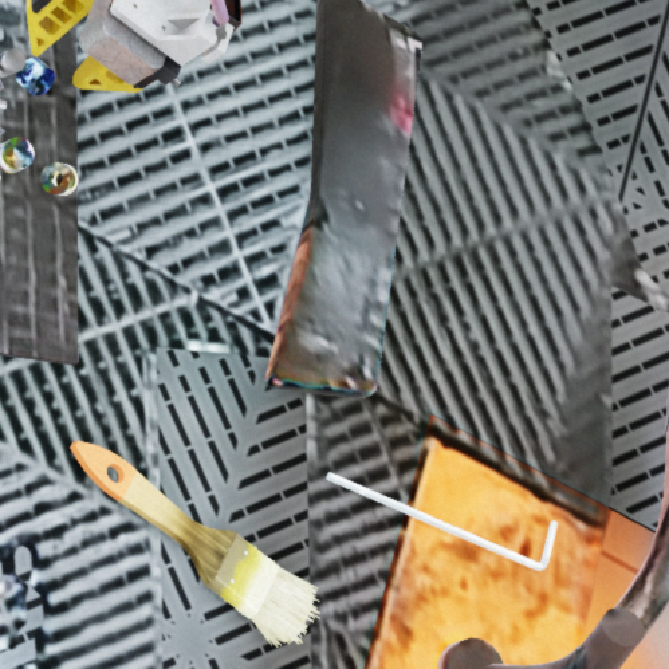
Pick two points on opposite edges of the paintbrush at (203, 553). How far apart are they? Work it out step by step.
True span ≈ 15.8 cm
Endpoints: (86, 472), (306, 624)
Apparent span = √((306 - 86)² + (624 - 472)²) = 267 px
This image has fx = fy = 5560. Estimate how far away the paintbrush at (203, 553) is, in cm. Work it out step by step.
Distance = focal length × true span / apparent span = 5560 × 15.8 / 267 = 329.0 cm
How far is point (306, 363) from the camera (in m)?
3.204
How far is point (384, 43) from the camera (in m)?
3.294
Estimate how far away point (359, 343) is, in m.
3.231
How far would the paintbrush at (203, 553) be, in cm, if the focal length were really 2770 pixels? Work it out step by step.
Distance = focal length × true span / apparent span = 2770 × 15.8 / 267 = 163.9 cm
